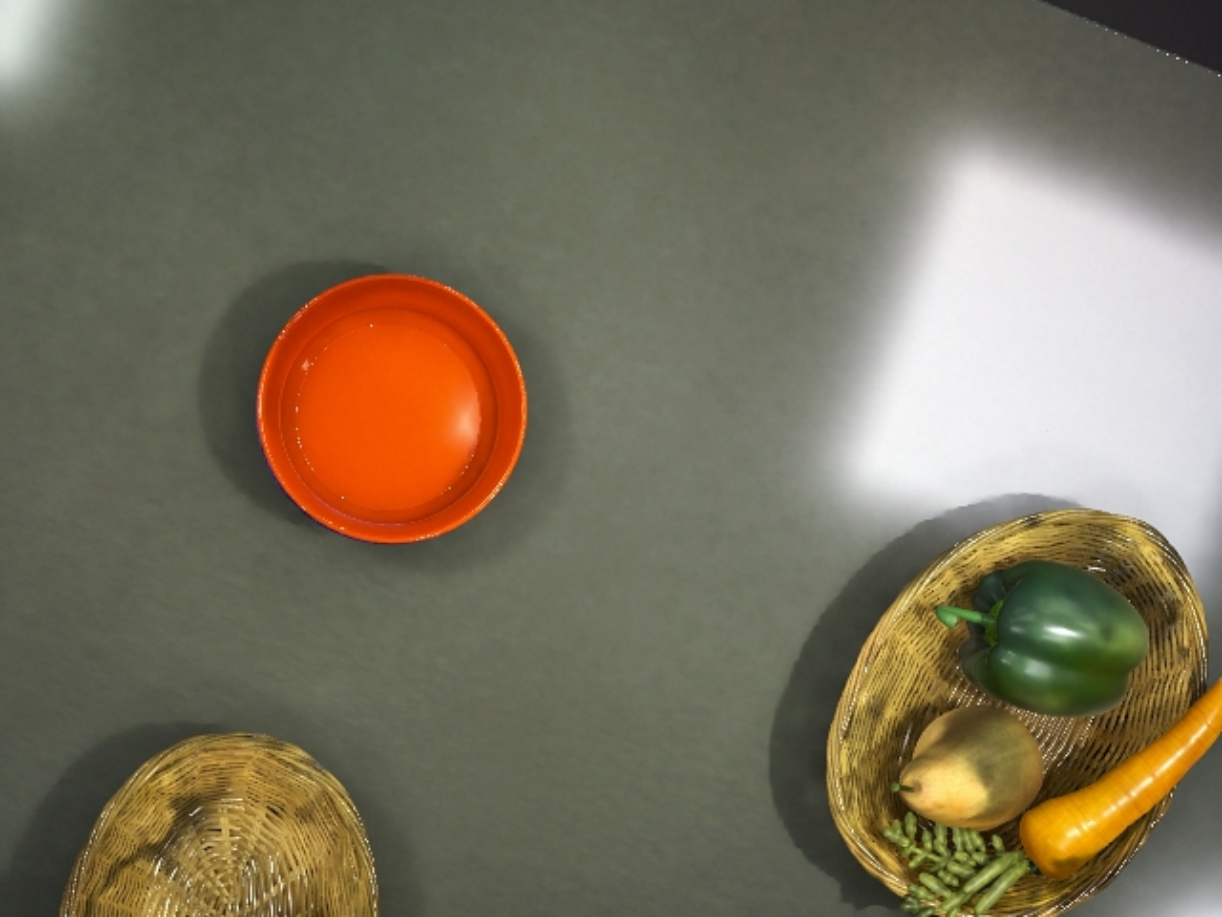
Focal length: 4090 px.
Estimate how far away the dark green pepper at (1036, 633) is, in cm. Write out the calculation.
Real size ~ 9.1 cm
Edges: (971, 600), (1128, 679)
Apparent size = sqrt((1128 - 971)**2 + (679 - 600)**2) = 176 px
Depth = focal length * real size / apparent size = 4090 * 9.1 / 176 = 211.5 cm
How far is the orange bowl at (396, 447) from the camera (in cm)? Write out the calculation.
Real size ~ 13.9 cm
Edges: (392, 273), (392, 542)
Apparent size = 542 - 273 = 269 px
Depth = focal length * real size / apparent size = 4090 * 13.9 / 269 = 211.3 cm
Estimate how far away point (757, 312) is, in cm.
217.8
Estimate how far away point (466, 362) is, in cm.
215.0
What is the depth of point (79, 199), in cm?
215.9
